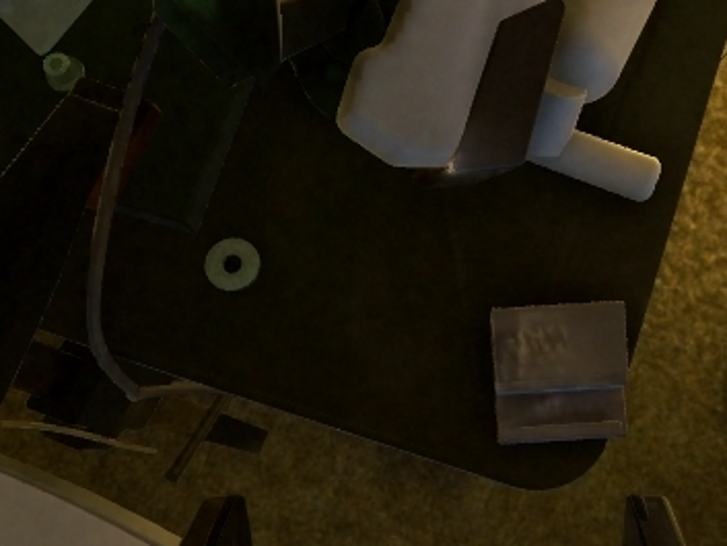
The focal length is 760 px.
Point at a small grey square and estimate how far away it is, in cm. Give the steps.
Position in the image: (585, 359)
Opposite edges: (556, 305), (564, 440)
Size in pixels = √((564 - 556)² + (440 - 305)²) = 135 px
True size ≈ 4.4 cm
Distance = focal length · true size / size in pixels = 760 · 4.4 / 135 = 24.8 cm
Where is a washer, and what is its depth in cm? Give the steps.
Position in the image: (250, 266)
Opposite edges: (214, 284), (253, 245)
Size in pixels = √((253 - 214)² + (284 - 245)²) = 55 px
True size ≈ 1.9 cm
Distance = focal length · true size / size in pixels = 760 · 1.9 / 55 = 26.3 cm
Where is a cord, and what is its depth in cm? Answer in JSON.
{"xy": [89, 316], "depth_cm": 23.6}
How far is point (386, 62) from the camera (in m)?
0.217
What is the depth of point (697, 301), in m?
1.084
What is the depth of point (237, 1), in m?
0.160
